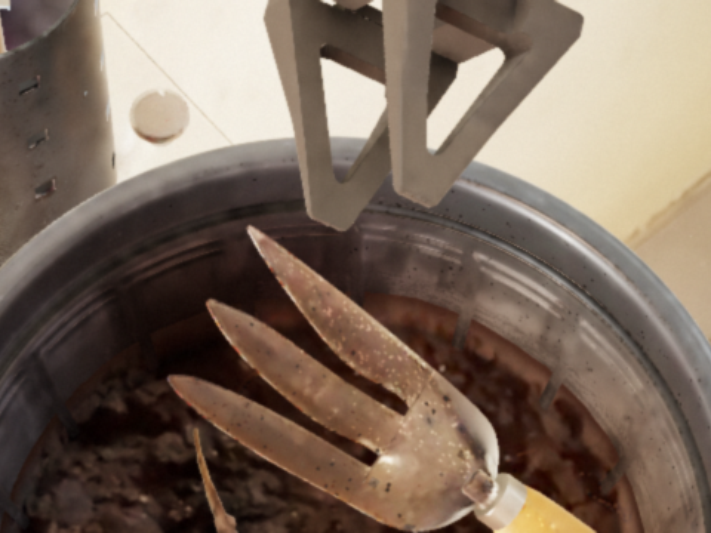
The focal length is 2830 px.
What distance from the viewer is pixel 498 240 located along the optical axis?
1122 mm

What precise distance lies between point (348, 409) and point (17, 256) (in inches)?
9.30

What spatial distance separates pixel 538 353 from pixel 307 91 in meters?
0.26

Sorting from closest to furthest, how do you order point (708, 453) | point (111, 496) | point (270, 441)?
point (270, 441) < point (708, 453) < point (111, 496)

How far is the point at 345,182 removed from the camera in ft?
3.04

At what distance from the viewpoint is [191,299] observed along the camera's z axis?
1153 mm

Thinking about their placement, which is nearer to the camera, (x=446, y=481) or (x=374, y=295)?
(x=446, y=481)

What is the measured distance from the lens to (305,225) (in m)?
1.14

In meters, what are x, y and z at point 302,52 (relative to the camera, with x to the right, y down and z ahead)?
(-0.017, -0.070, 0.930)

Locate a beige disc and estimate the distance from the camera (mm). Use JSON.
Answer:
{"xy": [159, 117], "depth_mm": 1284}

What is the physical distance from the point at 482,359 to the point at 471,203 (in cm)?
8.3

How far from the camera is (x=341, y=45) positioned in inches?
36.97

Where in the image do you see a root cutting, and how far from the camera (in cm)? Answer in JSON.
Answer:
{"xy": [227, 520], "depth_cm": 112.4}

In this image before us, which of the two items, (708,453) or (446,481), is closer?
(446,481)

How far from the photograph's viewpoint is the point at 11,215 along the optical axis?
120.3 cm

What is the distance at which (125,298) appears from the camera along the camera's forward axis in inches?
44.50

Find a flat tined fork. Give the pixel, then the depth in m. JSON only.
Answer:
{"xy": [440, 462], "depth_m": 0.900}

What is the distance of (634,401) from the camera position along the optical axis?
1.11m

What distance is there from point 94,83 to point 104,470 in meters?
0.16

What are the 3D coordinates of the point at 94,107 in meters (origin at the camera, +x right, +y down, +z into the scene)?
(-0.109, -0.067, 1.185)
